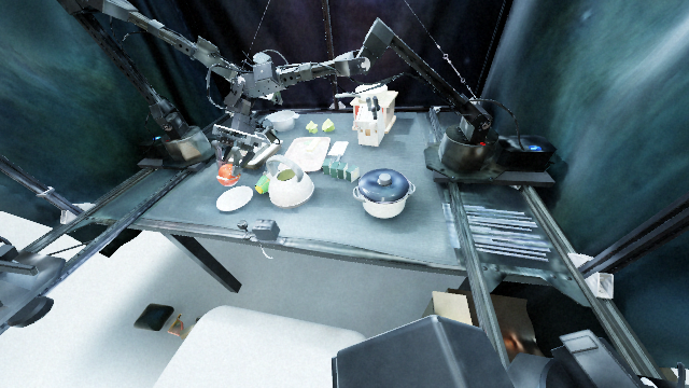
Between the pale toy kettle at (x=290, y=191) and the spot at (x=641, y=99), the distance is 0.64 m.
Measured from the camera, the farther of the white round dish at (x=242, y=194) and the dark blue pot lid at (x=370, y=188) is the white round dish.
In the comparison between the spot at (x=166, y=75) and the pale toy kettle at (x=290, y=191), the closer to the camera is the pale toy kettle at (x=290, y=191).
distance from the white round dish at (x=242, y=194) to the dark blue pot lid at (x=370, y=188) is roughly 0.39 m
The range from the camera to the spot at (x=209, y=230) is 0.52 m.
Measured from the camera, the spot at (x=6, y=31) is 0.48 m away.
